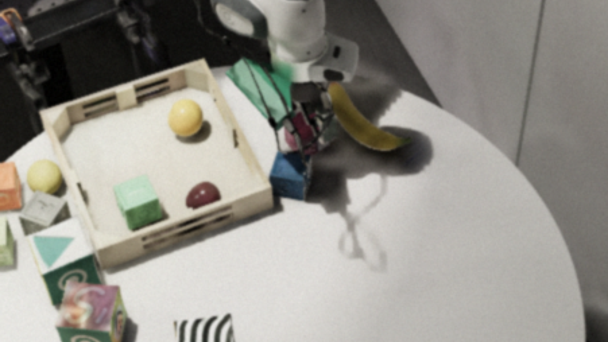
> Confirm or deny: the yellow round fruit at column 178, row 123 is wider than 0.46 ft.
no
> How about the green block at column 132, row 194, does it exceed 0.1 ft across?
yes
